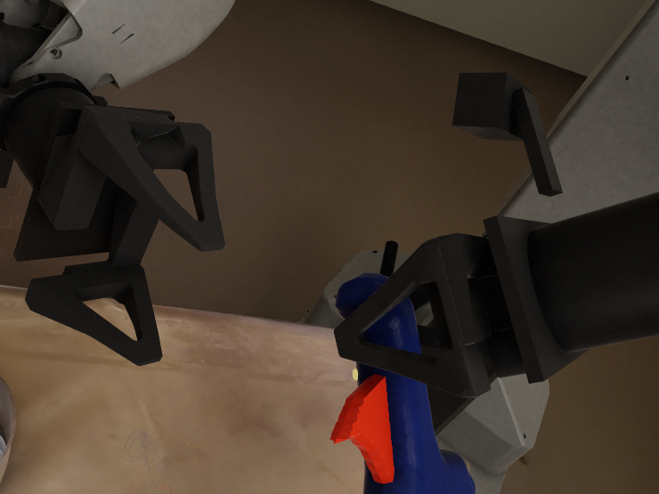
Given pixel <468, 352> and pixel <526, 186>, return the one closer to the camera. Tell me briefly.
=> It looks like pixel <468, 352> is nearer.
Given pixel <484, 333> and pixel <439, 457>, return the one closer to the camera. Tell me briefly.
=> It looks like pixel <484, 333> is nearer.
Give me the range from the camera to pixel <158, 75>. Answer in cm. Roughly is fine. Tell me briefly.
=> Estimated at 212 cm.
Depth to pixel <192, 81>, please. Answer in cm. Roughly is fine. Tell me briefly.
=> It's 217 cm away.
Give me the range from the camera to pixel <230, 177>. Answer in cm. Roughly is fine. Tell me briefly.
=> Its depth is about 190 cm.
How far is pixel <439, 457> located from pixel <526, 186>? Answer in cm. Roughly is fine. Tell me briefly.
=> ~47 cm
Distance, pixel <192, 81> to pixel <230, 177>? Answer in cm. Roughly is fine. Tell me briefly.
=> Looks like 49 cm.
